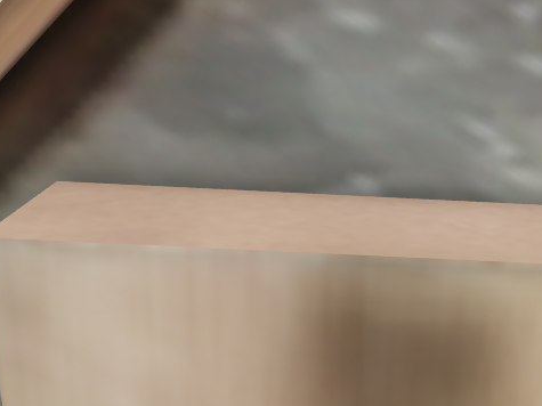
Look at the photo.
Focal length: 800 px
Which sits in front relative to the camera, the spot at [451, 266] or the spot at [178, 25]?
the spot at [451, 266]

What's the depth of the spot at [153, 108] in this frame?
111 mm

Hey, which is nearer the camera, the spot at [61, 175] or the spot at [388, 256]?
the spot at [388, 256]

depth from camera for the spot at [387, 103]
107 mm

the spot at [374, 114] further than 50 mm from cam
yes

